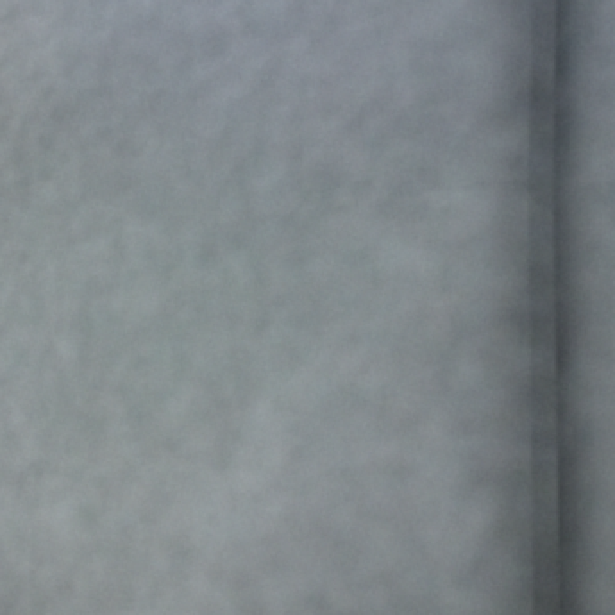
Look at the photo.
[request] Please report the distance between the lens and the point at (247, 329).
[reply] 9.5 cm.
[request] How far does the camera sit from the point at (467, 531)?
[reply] 8.0 cm.
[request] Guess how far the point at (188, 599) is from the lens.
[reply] 9.2 cm.
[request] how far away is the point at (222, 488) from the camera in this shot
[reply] 9.3 cm.
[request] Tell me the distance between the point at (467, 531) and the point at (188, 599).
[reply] 2.6 cm.
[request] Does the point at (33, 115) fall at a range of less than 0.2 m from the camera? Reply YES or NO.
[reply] YES.
